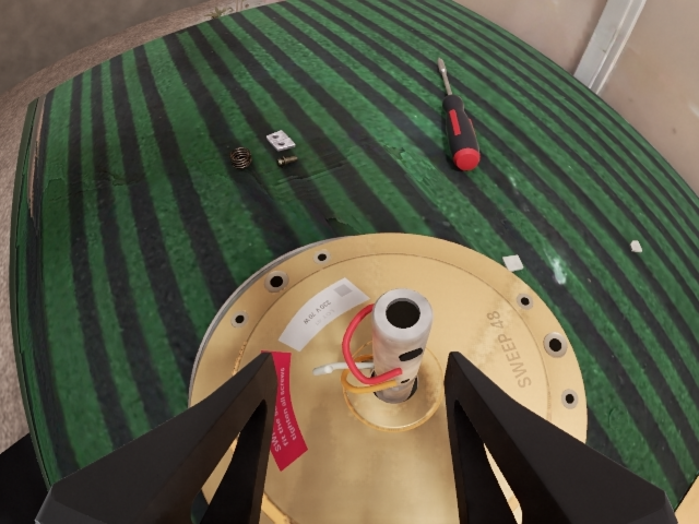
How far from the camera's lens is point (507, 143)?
0.34m

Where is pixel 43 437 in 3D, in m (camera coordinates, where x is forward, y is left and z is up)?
(0.176, 0.230, -0.132)

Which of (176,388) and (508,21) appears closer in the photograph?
(176,388)

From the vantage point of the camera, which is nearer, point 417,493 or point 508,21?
point 417,493

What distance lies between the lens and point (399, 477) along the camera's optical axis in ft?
0.36

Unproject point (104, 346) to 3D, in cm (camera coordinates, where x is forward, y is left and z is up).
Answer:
(21.7, 18.2, -6.3)

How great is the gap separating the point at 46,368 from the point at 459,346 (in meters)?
0.29

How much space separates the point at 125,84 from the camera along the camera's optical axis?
0.38 meters

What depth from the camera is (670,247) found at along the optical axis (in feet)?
0.96

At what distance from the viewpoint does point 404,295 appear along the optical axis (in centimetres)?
8.9

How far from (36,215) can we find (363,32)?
0.49 meters

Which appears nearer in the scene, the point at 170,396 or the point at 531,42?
the point at 170,396

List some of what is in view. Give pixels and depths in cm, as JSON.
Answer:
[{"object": "screwdriver", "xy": [459, 145], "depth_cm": 29.7}]

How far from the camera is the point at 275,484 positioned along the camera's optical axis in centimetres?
11.5

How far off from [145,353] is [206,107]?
271 mm

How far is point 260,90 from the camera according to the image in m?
0.37

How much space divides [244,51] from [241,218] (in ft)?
0.96

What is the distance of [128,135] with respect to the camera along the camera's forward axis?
1.077 ft
